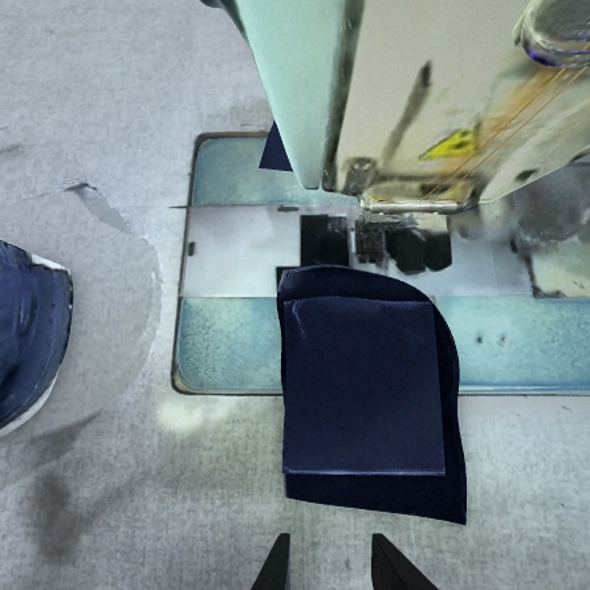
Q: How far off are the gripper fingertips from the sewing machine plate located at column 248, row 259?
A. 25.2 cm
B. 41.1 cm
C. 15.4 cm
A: C.
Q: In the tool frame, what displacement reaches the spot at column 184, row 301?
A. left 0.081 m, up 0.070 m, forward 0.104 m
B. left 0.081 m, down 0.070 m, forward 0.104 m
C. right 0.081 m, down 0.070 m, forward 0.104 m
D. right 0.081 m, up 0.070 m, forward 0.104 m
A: A.
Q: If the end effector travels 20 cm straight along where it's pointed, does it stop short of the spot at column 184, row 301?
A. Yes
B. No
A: B.
